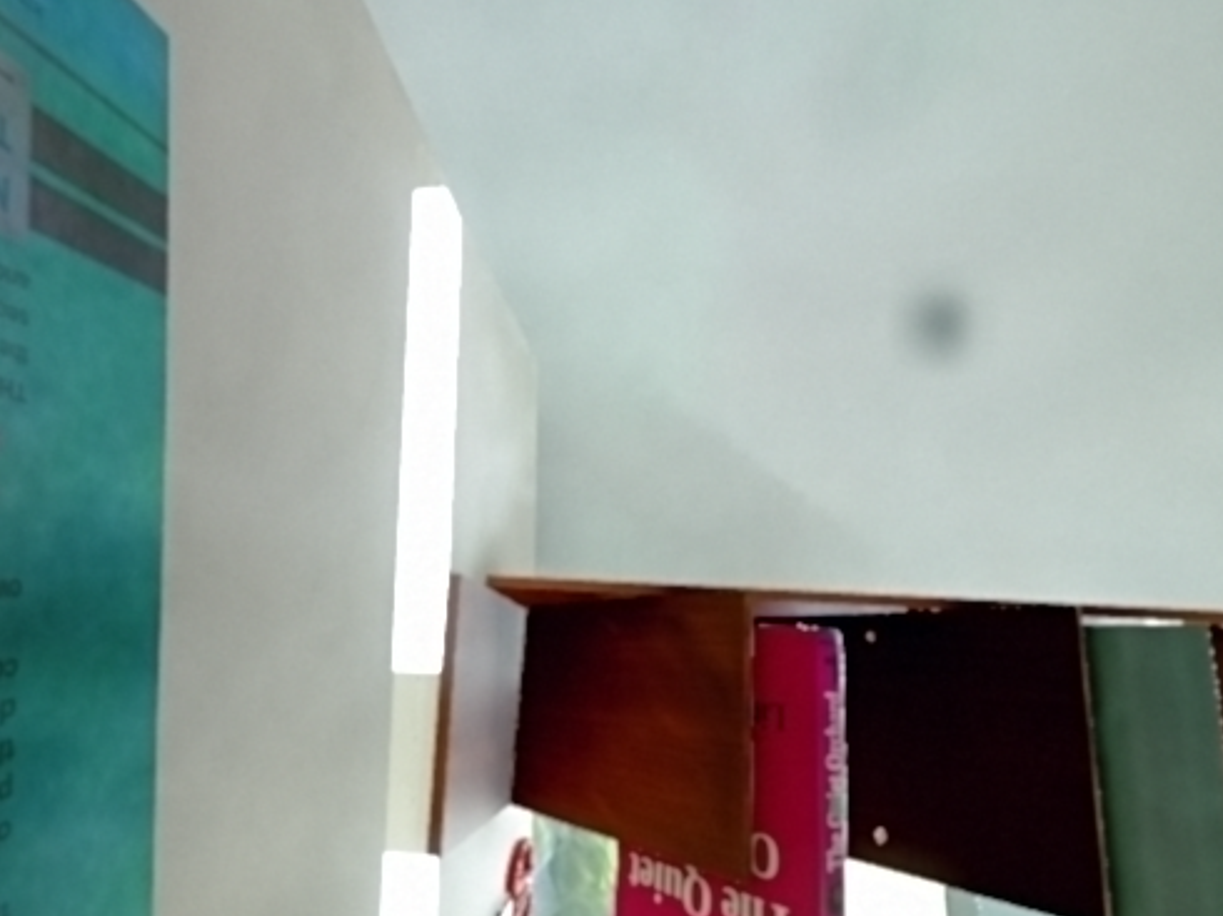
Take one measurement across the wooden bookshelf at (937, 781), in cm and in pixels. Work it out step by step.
Actual span ≈ 18.0 cm
Edge pixels: (931, 883), (949, 596)
Span in pixels = √((949 - 931)² + (883 - 596)²) = 288 px
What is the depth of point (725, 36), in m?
1.071
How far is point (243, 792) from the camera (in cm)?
23.9
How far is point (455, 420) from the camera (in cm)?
49.8
